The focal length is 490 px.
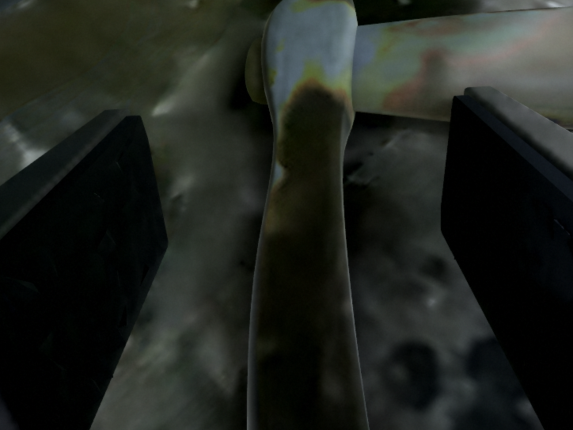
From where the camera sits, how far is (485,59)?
10.0cm

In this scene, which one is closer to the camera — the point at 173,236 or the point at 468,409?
the point at 468,409

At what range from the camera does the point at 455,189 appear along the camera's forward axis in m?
0.074

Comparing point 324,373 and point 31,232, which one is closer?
point 31,232

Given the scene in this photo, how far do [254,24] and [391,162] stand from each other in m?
0.064

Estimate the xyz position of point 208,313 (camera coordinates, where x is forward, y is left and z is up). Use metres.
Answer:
(0.101, 0.016, -0.020)

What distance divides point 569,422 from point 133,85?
0.412ft

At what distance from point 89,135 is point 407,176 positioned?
0.074m

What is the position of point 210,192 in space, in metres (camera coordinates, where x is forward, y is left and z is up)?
(0.116, 0.018, 0.005)

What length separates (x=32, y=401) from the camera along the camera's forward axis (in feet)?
0.142

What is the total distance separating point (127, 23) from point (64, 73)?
26 mm

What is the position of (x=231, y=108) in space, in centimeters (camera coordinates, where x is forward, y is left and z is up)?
(12.9, 1.5, 2.8)

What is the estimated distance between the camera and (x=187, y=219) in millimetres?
112

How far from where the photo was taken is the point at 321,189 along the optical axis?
0.295 ft

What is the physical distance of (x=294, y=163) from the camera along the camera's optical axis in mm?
95

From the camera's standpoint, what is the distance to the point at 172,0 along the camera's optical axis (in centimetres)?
15.5

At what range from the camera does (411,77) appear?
10.4cm

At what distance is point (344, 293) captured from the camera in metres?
0.077

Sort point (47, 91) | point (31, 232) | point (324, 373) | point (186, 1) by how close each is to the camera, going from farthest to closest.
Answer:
point (186, 1) → point (47, 91) → point (324, 373) → point (31, 232)

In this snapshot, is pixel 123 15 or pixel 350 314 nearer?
pixel 350 314

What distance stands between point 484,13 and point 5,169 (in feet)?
0.389

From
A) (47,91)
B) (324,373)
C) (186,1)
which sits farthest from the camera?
(186,1)
